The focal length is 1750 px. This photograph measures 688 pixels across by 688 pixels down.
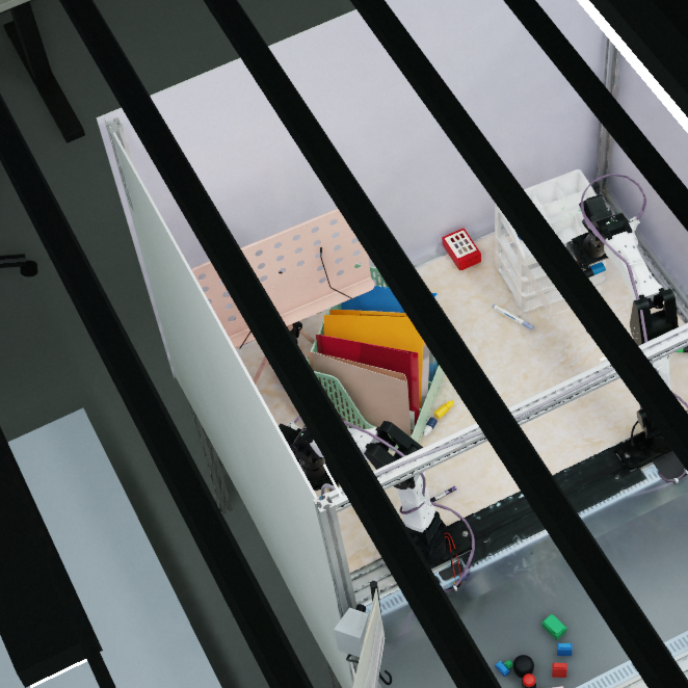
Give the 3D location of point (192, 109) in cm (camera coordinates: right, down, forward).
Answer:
(-32.7, -50.6, 378.1)

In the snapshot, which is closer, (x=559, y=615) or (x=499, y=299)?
(x=559, y=615)

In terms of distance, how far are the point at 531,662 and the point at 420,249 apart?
1200mm

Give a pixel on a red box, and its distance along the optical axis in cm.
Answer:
[461, 262], 449.5 cm

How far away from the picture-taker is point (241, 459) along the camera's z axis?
3.939m

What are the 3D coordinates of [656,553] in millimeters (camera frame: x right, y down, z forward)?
(717, 481, 4026)

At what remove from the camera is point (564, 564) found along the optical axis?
4.028 metres

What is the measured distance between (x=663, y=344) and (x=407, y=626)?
1074 mm

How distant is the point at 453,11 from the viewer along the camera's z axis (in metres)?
3.930

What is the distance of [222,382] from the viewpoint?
12.045 feet

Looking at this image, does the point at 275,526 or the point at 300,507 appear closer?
the point at 300,507

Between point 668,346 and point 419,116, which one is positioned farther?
point 419,116

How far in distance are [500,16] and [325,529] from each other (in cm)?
143.9

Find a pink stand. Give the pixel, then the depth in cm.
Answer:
(297, 293), 391.8 cm

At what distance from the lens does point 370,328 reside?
410.6cm

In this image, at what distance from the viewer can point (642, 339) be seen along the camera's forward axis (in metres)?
3.889

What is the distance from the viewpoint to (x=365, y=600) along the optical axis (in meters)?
4.029

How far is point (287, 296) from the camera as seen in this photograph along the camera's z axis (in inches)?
153.93

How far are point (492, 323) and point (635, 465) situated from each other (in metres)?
0.542
